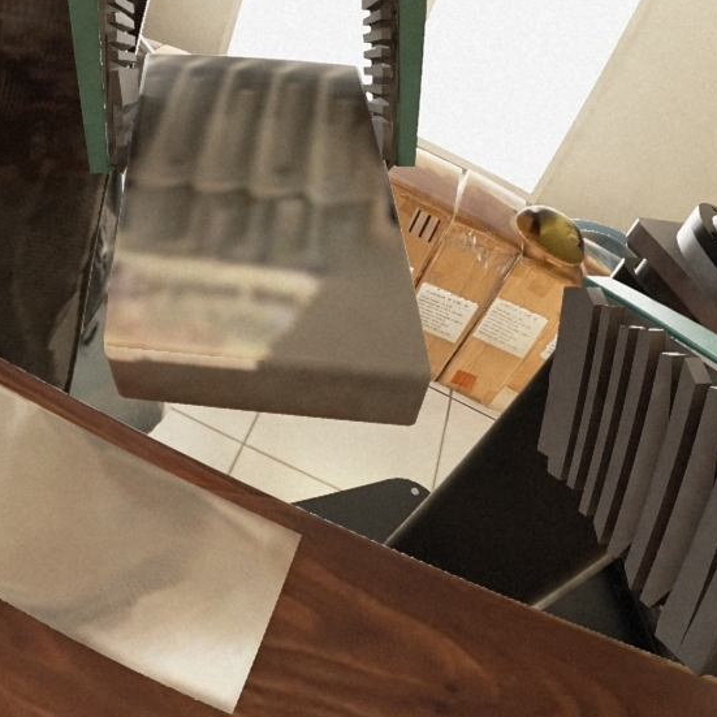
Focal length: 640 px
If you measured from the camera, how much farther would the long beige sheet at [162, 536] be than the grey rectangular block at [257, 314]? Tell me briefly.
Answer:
Just about 171 mm.
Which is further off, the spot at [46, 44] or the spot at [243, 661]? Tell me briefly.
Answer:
The spot at [46, 44], by depth.
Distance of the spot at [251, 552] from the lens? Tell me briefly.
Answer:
Around 298 mm.
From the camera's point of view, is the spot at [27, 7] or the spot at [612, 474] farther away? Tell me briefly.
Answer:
The spot at [27, 7] is deeper.
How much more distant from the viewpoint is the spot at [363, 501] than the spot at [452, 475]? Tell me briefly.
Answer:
The spot at [363, 501] sits 395 mm further back.
